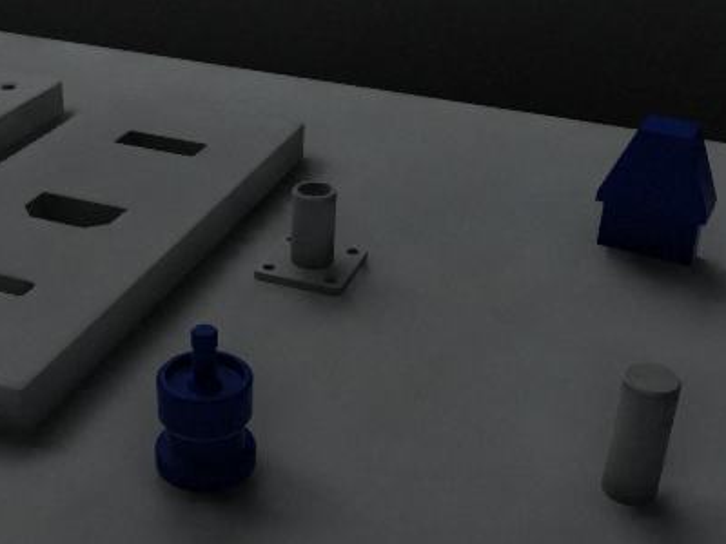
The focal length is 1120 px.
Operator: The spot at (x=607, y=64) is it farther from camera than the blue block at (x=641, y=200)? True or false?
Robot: True.
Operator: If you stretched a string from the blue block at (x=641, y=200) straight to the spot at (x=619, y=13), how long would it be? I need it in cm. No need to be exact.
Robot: ~20cm.
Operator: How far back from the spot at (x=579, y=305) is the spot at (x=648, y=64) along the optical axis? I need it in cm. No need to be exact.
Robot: ~15cm.
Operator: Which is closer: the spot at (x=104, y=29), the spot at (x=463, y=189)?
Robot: The spot at (x=463, y=189).
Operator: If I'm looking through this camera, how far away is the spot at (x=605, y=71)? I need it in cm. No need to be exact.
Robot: ~35cm.
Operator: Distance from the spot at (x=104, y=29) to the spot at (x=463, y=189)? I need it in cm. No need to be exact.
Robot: ~17cm.
